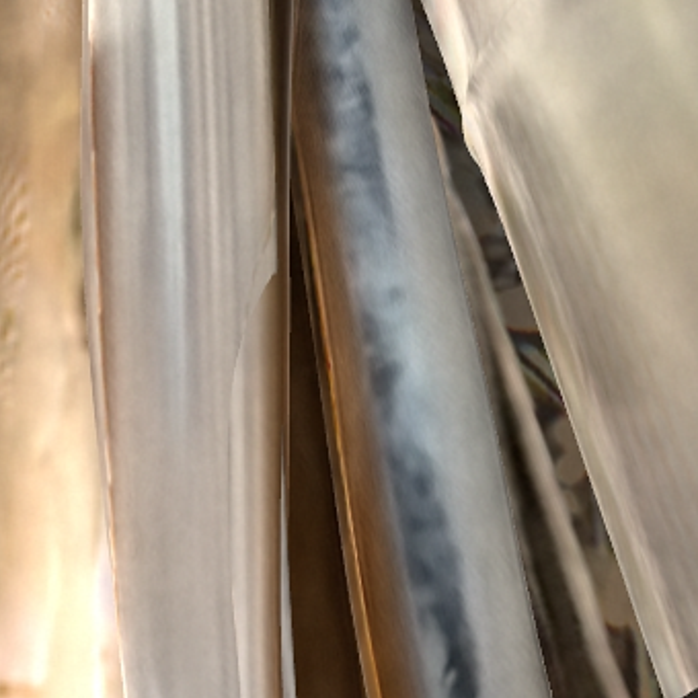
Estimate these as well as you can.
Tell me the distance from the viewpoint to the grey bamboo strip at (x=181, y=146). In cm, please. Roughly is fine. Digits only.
14

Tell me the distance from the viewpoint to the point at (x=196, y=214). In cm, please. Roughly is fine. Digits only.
14

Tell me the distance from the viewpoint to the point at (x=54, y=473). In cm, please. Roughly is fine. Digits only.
14

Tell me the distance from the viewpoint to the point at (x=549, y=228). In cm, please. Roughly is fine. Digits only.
14

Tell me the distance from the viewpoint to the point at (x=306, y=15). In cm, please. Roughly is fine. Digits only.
16

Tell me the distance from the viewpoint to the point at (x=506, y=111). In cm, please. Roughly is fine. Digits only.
14

